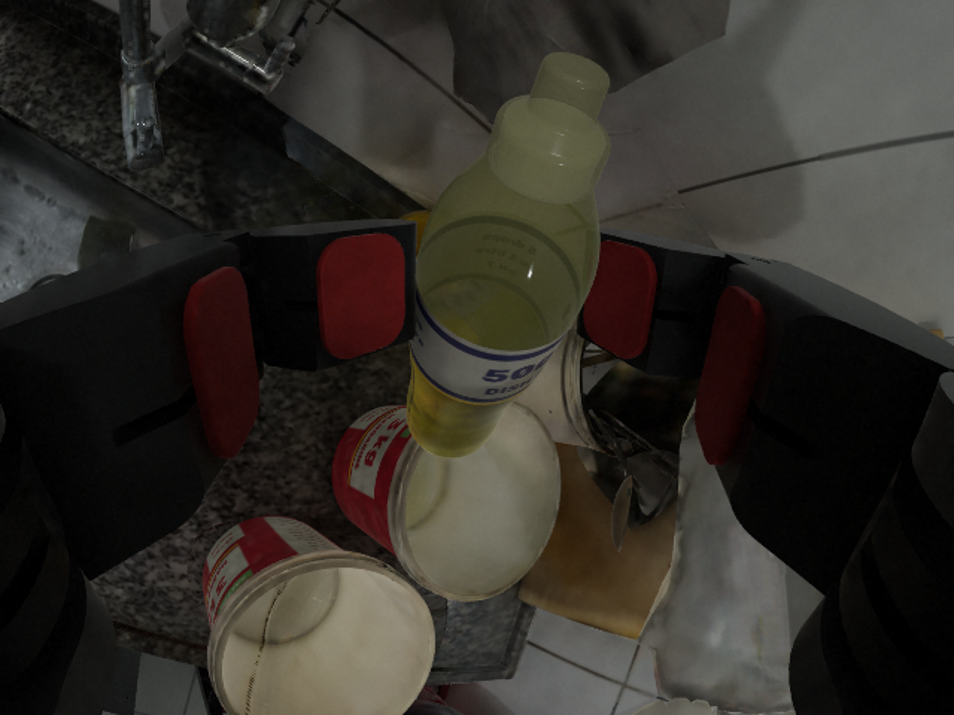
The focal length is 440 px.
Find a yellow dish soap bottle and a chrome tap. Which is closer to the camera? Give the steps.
Yellow dish soap bottle: at (531, 289), depth: about 11.2 cm
Chrome tap: at (143, 64), depth: about 16.6 cm
Depths: 11.2 < 16.6
Closer: yellow dish soap bottle
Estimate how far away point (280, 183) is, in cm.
42.3
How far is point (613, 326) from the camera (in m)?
0.133
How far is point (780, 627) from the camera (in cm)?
12.4
